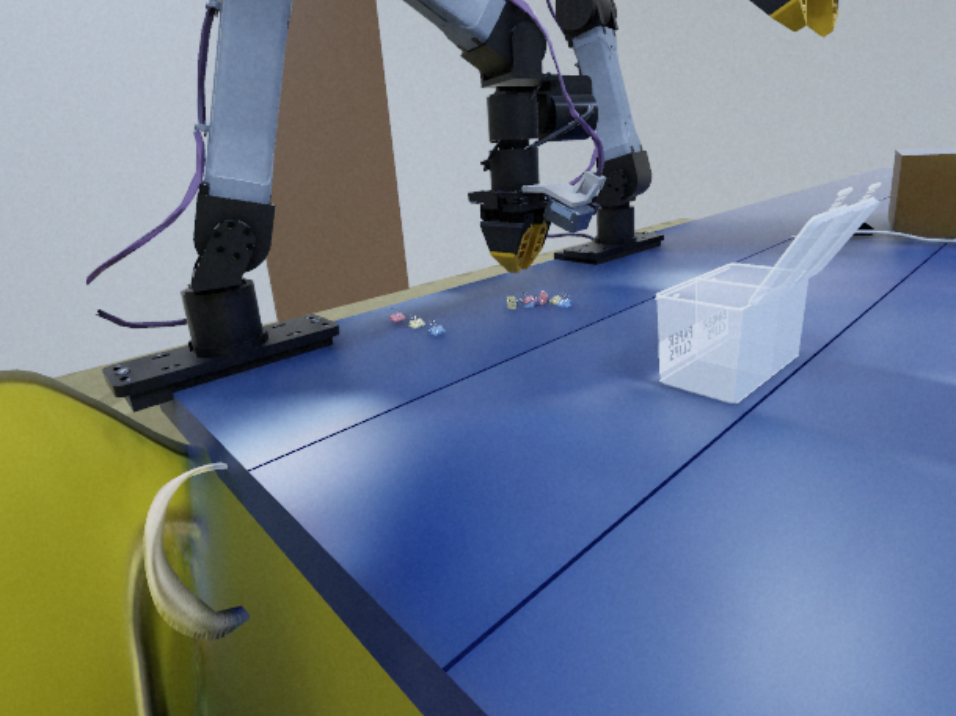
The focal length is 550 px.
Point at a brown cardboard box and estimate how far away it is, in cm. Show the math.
Position in the image: (955, 208)
Opposite edges: (954, 147), (954, 236)
Span in the image = 236 - 147 = 89 px
Physical span ~ 14.9 cm
Distance = focal length * physical span / span in the image = 550 * 14.9 / 89 = 92.1 cm
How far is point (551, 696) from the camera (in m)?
0.194
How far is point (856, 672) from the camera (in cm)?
19.5
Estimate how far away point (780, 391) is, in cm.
40.5
